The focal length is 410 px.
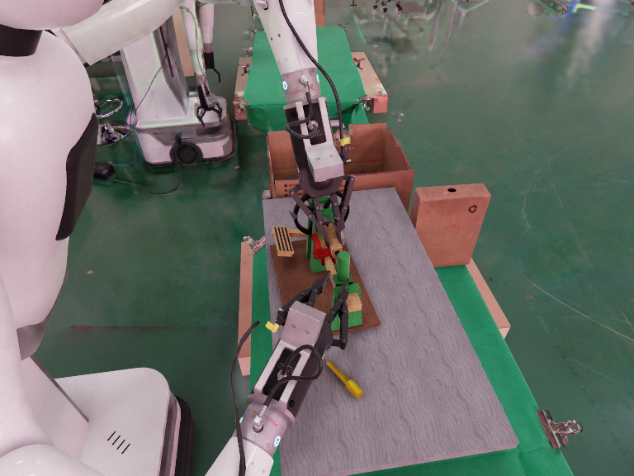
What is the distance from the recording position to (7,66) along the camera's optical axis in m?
0.461

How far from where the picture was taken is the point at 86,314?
189.9 cm

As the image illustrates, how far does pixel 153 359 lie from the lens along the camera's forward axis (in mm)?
1717

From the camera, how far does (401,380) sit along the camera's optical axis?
717 millimetres

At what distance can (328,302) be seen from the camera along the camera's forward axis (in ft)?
2.740

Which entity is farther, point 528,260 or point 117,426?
point 528,260

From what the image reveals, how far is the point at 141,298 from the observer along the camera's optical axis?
1962mm

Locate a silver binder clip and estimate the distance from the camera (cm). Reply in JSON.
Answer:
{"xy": [545, 416], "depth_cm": 82.8}

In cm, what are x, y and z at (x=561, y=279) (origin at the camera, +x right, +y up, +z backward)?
(119.7, -20.4, -200.0)

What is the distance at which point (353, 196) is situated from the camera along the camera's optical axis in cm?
112.5

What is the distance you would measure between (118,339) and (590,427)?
189.3cm

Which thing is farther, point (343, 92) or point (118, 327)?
point (343, 92)

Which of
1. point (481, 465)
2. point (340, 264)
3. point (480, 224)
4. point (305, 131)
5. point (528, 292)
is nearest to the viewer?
point (305, 131)

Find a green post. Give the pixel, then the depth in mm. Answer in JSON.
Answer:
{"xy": [340, 259], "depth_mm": 697}

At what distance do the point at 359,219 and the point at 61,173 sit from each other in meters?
0.680

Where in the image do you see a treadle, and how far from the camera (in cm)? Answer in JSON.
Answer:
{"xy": [279, 234], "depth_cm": 89.8}

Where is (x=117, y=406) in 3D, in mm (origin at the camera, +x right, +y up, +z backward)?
(-619, -522, -1278)

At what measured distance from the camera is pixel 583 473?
136.2 centimetres

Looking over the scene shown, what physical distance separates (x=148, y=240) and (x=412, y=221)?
1.693 metres

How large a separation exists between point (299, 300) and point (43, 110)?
42.8 centimetres
